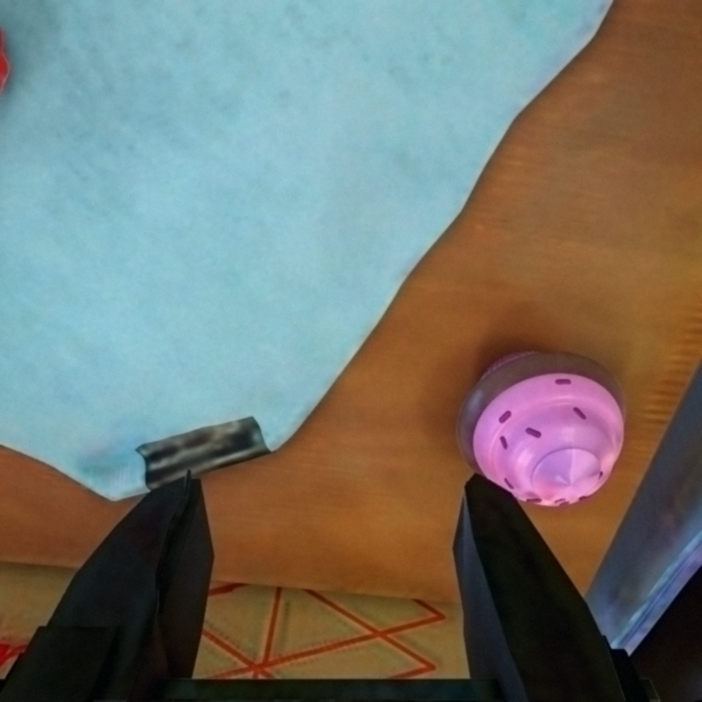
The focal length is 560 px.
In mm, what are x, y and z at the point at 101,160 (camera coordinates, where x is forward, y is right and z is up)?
(161, -71, 55)

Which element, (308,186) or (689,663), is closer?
(308,186)

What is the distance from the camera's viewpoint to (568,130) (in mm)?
162

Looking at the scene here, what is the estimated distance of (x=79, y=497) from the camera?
0.223 meters

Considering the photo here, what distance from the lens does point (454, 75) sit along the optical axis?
15.2cm

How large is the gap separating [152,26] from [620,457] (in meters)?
0.214

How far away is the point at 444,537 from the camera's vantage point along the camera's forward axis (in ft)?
0.778

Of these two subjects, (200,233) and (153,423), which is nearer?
(200,233)

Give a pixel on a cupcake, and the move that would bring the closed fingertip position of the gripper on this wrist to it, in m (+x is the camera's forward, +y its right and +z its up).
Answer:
[551,430], offset (0.035, 0.060, 0.014)

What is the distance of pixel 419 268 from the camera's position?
0.593 feet

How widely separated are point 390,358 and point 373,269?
0.114ft

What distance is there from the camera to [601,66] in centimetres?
15.4

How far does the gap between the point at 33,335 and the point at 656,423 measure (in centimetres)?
22.5

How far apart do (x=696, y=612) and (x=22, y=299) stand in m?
0.768

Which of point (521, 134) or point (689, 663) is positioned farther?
point (689, 663)

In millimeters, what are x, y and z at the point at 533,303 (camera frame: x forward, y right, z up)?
(187, 61, 16)

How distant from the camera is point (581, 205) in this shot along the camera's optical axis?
0.565 ft

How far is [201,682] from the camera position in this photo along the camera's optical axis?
0.276ft
